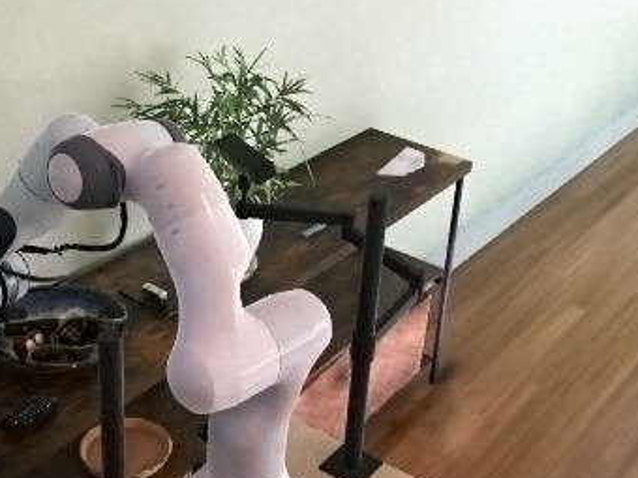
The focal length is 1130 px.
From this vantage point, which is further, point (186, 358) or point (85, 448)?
point (85, 448)

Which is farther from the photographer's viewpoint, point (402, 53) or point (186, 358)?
point (402, 53)

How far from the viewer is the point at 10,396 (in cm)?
208.0

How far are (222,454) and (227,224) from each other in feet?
1.049

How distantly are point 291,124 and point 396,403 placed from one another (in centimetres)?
94.8

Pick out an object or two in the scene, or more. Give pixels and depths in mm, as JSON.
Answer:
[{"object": "green plant", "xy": [233, 104], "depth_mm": 2204}]

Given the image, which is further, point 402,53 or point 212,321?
point 402,53

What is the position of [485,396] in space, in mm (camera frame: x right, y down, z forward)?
(502, 473, 3430)

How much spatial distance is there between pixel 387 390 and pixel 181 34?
126.8cm

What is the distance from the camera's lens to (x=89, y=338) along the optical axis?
220.4 cm

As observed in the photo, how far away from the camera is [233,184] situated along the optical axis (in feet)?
7.567

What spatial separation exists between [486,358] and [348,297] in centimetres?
70.9

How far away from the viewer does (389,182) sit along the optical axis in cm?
295.7

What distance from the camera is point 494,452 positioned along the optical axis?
10.515 ft

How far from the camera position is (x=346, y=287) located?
3.146 m

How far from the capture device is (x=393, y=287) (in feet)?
10.380

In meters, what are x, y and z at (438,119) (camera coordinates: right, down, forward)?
(0.386, -0.388, 3.620)

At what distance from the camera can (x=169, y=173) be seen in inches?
59.56
